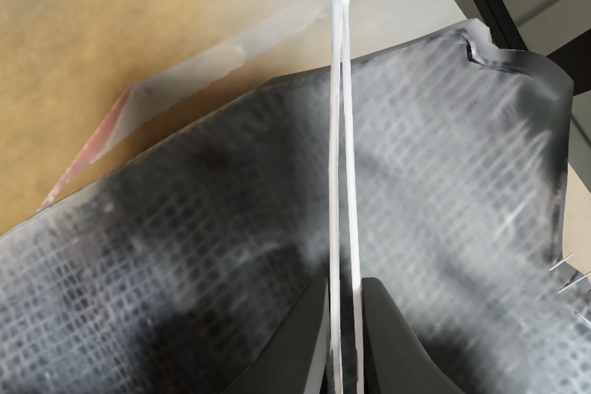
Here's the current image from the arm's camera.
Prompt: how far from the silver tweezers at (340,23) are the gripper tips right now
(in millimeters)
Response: 51

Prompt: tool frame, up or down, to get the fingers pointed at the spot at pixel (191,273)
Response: down

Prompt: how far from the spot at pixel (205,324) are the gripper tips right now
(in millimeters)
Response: 49

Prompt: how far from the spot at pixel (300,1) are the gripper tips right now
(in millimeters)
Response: 112

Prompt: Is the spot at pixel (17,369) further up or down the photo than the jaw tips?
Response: down

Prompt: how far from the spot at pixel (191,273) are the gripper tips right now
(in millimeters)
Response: 52

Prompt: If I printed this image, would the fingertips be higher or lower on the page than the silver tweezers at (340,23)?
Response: lower

